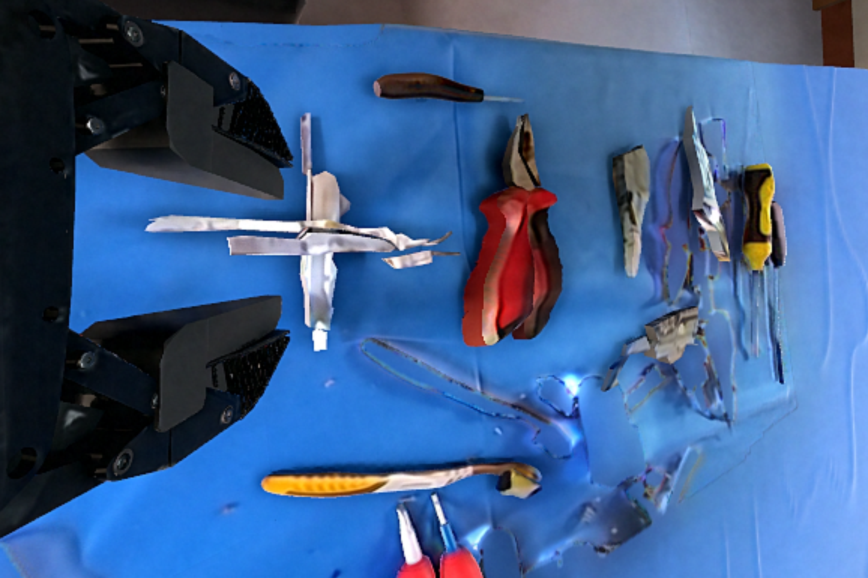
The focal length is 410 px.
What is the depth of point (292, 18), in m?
0.641
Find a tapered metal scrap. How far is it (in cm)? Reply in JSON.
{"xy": [631, 177], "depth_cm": 34.8}
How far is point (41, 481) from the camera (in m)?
0.083
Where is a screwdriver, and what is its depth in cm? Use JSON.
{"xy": [777, 237], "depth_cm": 46.6}
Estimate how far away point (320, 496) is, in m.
0.223
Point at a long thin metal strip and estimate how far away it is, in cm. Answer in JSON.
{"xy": [362, 243], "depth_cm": 21.4}
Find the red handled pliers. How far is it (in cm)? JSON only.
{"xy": [529, 272], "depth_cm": 28.7}
